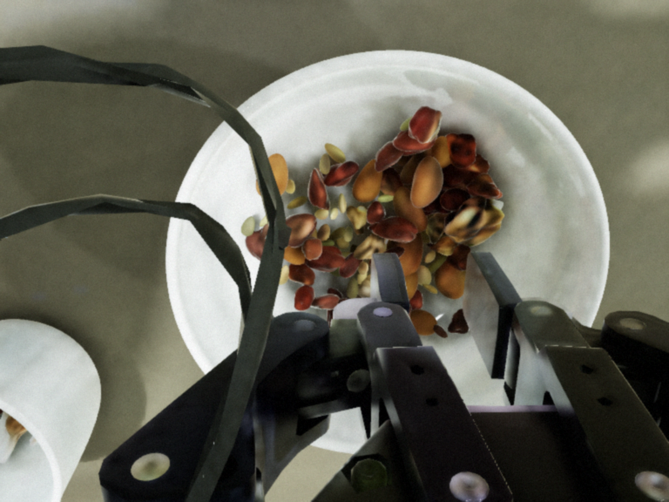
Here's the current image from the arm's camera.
From the lens, the cranberry located at [464, 166] is about 235 millimeters away.
In the comparison between the almond located at [361, 188] and the spot at [394, 300], the closer to the camera is the spot at [394, 300].
The depth of the dried fruit located at [353, 261] is 253 millimeters.
From the lens, the spot at [503, 30] is about 245 millimeters away.
Relative to the camera, the spot at [446, 221] sits at a depth of 245 millimeters.
Of the spot at [233, 274] and the spot at [62, 329], the one sitting further away is the spot at [62, 329].
The range from the camera to the spot at [94, 218] is 270 millimeters.
